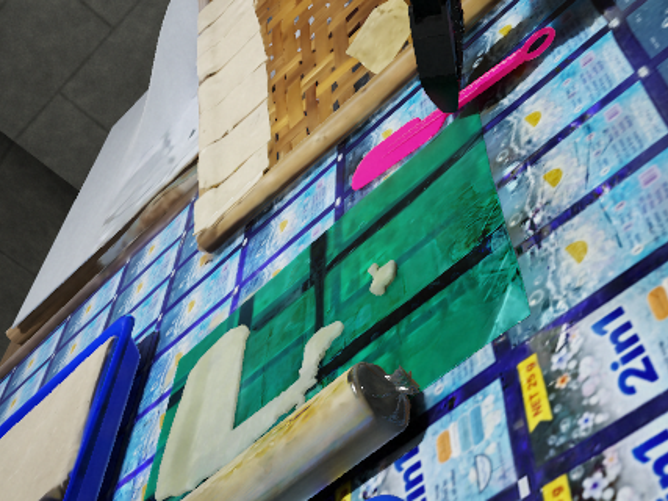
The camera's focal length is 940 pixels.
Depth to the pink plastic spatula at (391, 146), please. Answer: The camera sees the pink plastic spatula at (391, 146) at a depth of 76.2 centimetres.
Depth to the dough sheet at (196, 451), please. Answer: The camera's distance to the dough sheet at (196, 451) comes out to 67.3 centimetres.
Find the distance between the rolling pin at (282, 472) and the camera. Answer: In camera coordinates, the rolling pin at (282, 472) has a depth of 50.2 centimetres.
